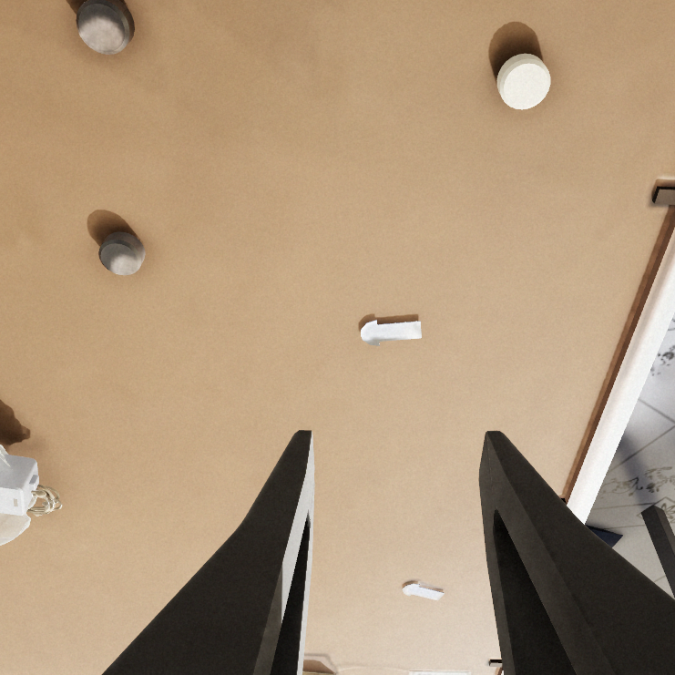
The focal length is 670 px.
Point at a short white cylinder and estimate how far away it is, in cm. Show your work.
Position in the image: (530, 71)
Endpoints: (497, 81), (550, 81)
Apparent span = 550 - 497 = 53 px
Physical span ≈ 1.2 cm
Depth = focal length · physical span / apparent span = 670 · 1.2 / 53 = 15.2 cm
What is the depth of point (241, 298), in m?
0.198
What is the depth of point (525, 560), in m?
0.103
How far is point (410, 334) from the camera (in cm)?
20.4
